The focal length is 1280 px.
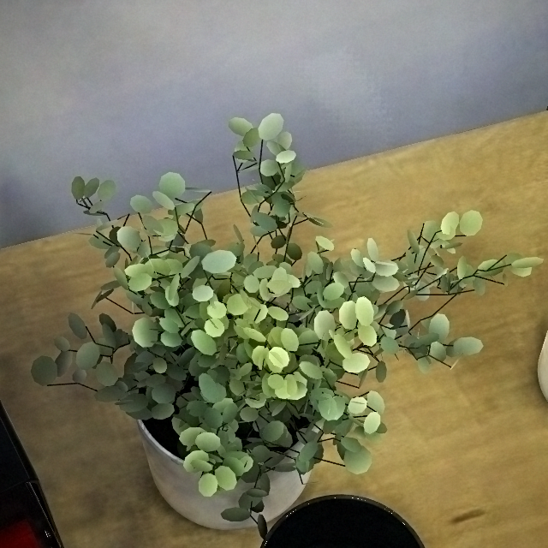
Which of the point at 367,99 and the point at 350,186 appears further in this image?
the point at 367,99

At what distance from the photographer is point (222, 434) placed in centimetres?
57.2

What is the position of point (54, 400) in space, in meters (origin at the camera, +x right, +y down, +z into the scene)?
(-0.126, 0.072, 0.735)

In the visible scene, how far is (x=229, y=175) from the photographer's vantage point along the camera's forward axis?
88.3 centimetres

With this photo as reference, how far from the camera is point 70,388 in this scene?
2.424 feet

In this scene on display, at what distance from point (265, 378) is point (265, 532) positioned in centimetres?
8.2

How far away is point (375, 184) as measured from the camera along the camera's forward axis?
32.09 inches

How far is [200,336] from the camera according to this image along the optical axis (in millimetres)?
538

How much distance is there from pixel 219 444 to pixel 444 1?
15.38 inches

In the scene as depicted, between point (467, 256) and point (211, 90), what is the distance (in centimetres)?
19.1

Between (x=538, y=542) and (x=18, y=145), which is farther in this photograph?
(x=18, y=145)

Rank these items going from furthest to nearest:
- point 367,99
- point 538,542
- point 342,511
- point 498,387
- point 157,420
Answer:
point 367,99 → point 498,387 → point 538,542 → point 157,420 → point 342,511

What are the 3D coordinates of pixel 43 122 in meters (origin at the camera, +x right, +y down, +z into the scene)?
(-0.140, -0.092, 0.777)

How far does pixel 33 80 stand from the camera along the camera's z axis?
74.7 centimetres

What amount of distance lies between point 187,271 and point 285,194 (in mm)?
69

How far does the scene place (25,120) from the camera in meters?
0.771

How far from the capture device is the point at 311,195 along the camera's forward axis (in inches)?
31.89

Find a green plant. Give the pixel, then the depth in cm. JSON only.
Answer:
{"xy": [231, 362], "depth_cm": 55.5}
